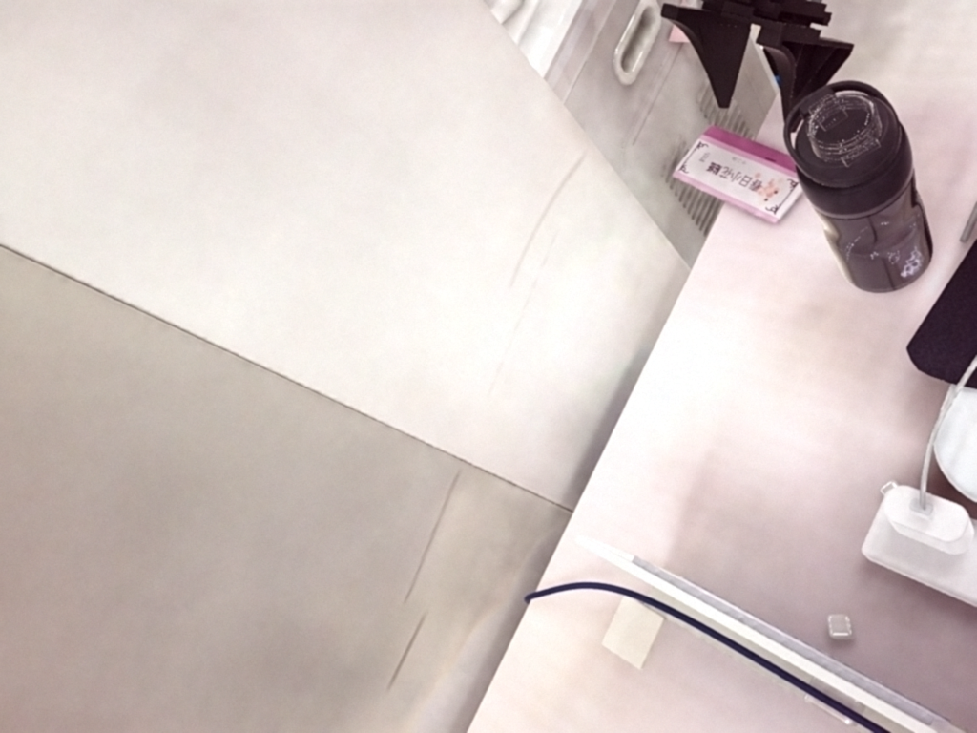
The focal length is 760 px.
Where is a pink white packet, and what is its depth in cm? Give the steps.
Pixel: (741, 168)
Endpoints: (728, 202), (756, 142)
Span in the image = sqrt((756 - 728)**2 + (202 - 142)**2) = 66 px
True span ~ 6.6 cm
Distance = focal length * true span / span in the image = 760 * 6.6 / 66 = 76.0 cm
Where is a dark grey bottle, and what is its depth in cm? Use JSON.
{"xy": [881, 264], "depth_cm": 58.3}
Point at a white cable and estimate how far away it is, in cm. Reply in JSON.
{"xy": [966, 376], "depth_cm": 46.3}
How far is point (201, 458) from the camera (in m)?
0.456
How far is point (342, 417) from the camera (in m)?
0.524
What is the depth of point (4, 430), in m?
0.375
